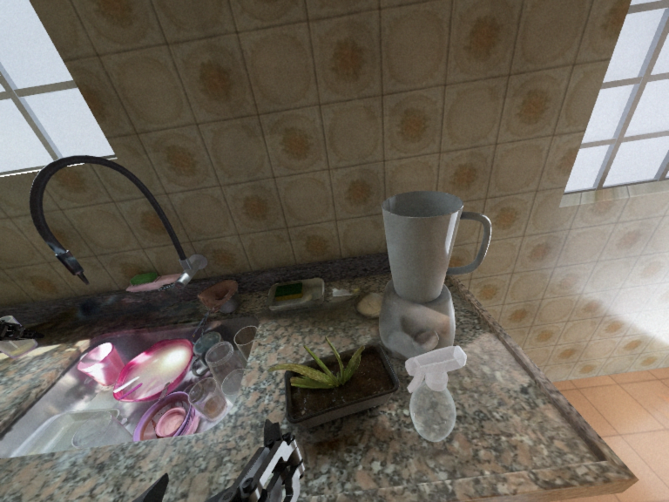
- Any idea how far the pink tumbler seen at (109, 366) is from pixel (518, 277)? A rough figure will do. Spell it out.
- One hundred thirty-six centimetres.
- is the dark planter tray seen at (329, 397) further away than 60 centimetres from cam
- No.
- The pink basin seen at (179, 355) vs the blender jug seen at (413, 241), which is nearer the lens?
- The blender jug.
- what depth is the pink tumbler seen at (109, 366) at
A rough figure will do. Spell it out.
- Seventy centimetres.
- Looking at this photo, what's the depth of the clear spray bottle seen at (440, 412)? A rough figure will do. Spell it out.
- Thirty-five centimetres.
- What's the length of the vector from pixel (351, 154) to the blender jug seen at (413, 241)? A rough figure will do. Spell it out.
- Thirty-five centimetres.
